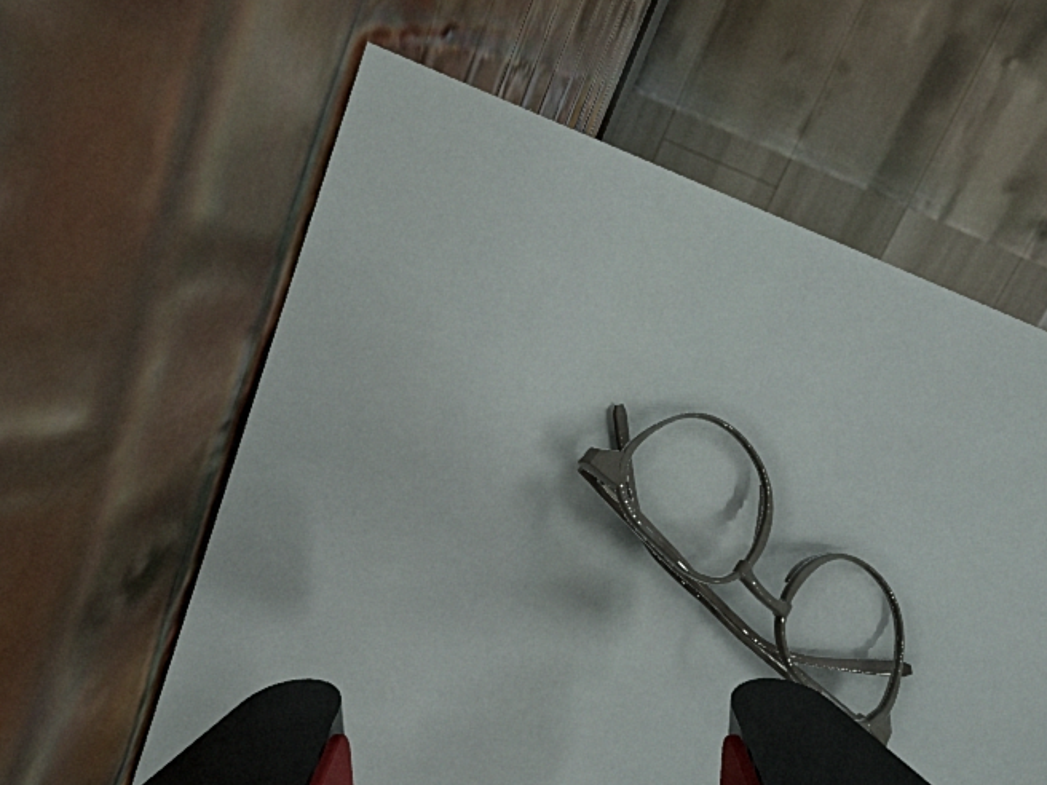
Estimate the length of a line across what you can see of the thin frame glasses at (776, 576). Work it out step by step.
True size ≈ 13.9 cm
Edges: (613, 411), (896, 698)
Size in pixels = √((896 − 613)² + (698 − 411)²) = 403 px
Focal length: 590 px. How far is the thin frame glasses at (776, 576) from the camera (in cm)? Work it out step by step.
Distance from the camera = focal length × true size / size in pixels = 590 × 13.9 / 403 = 20.3 cm
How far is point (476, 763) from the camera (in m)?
0.238
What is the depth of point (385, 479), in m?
0.220
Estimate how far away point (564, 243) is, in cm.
20.0
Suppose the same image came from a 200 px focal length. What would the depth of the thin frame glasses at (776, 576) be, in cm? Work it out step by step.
Distance from the camera = focal length × true size / size in pixels = 200 × 13.9 / 403 = 6.9 cm
